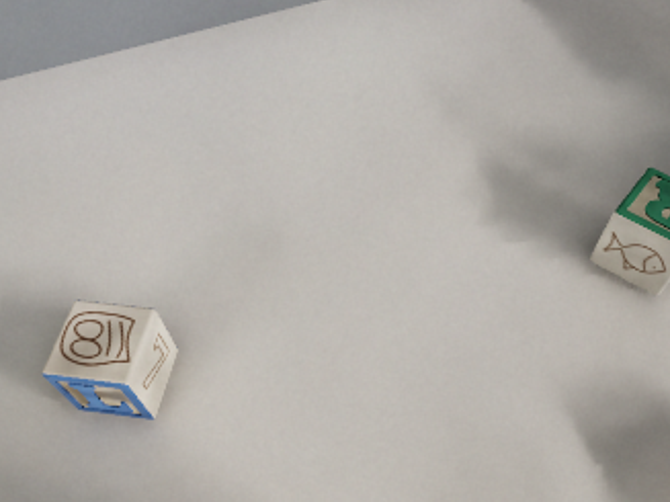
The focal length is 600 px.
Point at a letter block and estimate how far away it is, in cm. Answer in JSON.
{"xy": [107, 357], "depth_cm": 19.8}
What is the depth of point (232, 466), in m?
0.21
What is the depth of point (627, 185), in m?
0.27
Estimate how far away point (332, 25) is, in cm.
33.9
